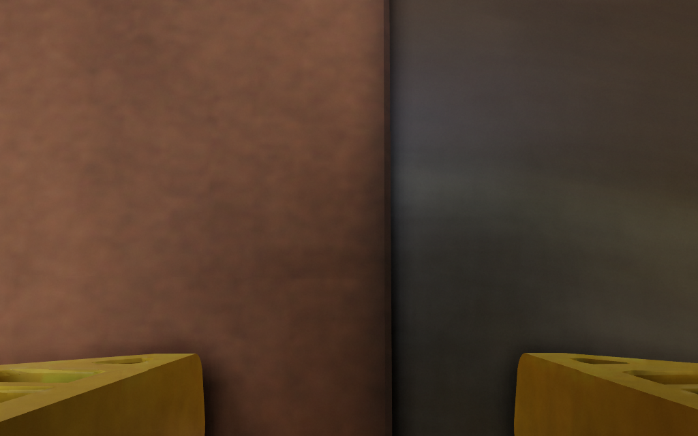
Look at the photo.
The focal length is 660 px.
How far into the scene is the spot at pixel 454,299, counting from the camera (centimetres)? No need to be exact.
11cm.
Could you check if the spot at pixel 514,132 is closer to the camera than 7.2cm? Yes or no?
No.
Is the spot at pixel 484,129 less than 5cm out from the lens? Yes or no?
No.
Could you estimate how far the spot at pixel 574,190 is from the camera (centimetres)? No need to be exact.
12cm.
How far does the camera sit from the spot at pixel 269,169 (centimetres)? No need to be exact.
11cm.
In this picture, how far from the camera is the spot at pixel 149,46 (centimetres)? No need to be exact.
12cm.
From the camera, how far is the spot at pixel 384,256 (centimetres)? No need to be exact.
11cm.
